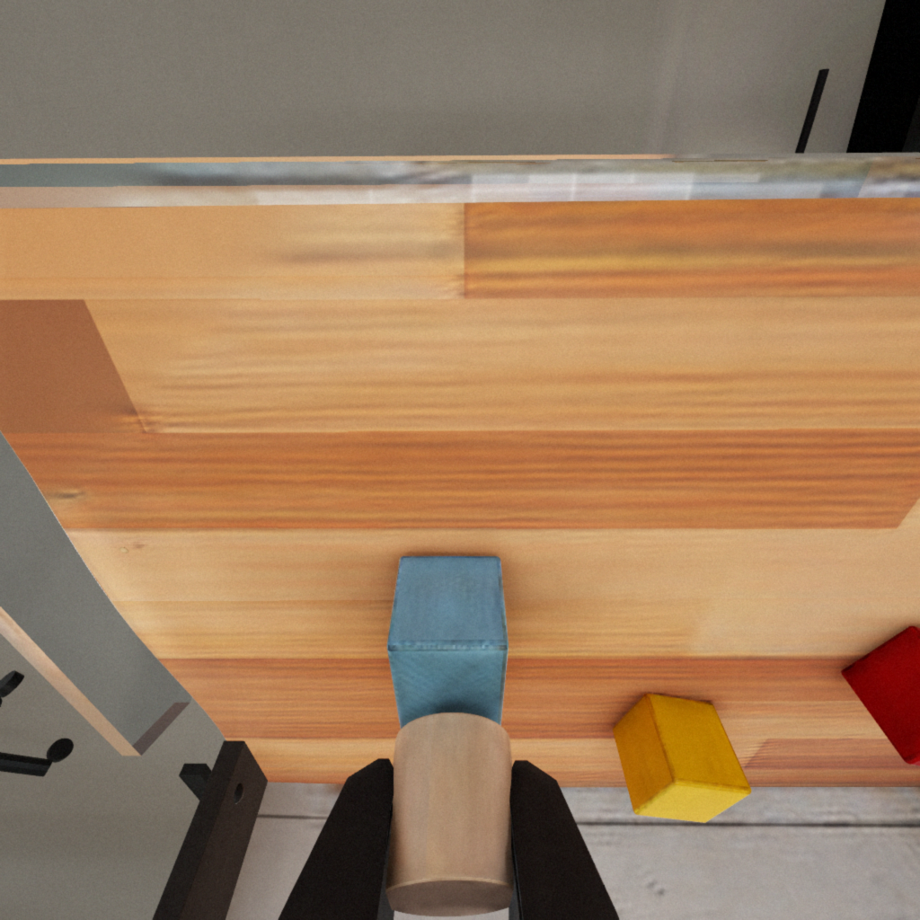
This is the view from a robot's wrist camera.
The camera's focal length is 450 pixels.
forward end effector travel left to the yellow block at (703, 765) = 3.6 cm.
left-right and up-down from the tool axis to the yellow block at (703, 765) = Right by 8.4 cm, down by 2.9 cm.
